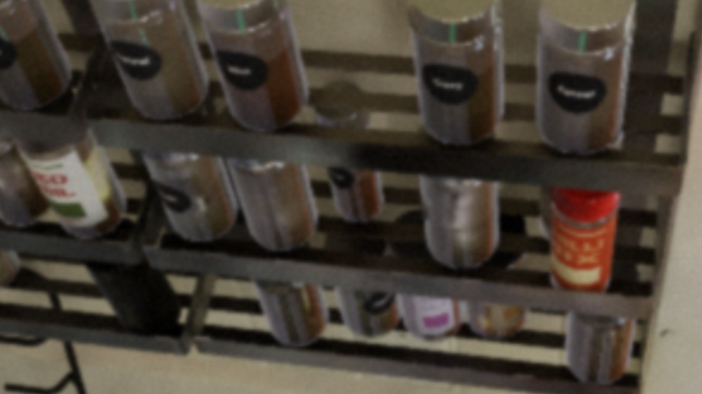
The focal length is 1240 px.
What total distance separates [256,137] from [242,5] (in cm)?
8.0

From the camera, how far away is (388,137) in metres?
0.644

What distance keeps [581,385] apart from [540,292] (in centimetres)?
12.5

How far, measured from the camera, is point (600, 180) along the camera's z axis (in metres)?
0.607

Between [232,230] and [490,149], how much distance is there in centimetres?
29.9

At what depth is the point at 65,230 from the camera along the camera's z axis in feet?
2.606

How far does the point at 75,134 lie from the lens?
0.664m

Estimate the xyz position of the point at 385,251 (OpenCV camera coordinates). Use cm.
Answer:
(2.2, 3.5, 78.7)

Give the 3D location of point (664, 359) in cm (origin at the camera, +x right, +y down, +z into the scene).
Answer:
(22.5, 11.7, 88.8)

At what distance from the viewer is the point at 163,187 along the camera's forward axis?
73.0 cm

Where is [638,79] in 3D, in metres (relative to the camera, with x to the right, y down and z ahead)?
(0.150, -0.061, 0.646)

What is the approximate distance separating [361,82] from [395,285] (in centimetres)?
12.1

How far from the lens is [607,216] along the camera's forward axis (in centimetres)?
64.8

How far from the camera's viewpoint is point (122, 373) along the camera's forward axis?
3.627 ft

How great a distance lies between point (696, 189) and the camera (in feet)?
2.345

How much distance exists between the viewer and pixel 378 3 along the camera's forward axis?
66.0 centimetres
